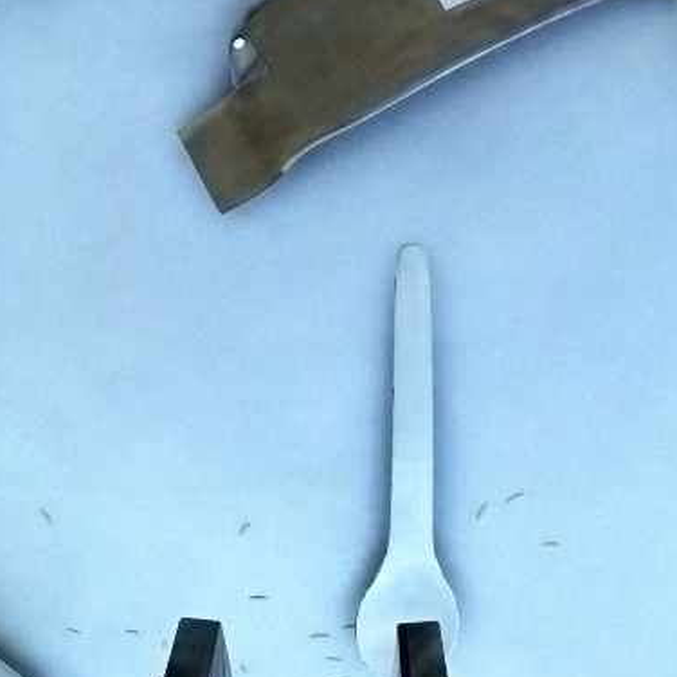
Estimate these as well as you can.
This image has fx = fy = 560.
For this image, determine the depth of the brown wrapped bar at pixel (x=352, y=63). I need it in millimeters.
about 110 millimeters
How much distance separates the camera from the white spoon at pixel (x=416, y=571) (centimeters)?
about 17 centimeters
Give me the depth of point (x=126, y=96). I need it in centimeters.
about 13 centimeters
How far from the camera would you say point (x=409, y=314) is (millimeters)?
about 141 millimeters
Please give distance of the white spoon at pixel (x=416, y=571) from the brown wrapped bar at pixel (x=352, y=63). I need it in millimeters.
about 148 millimeters
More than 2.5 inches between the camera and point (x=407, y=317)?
yes
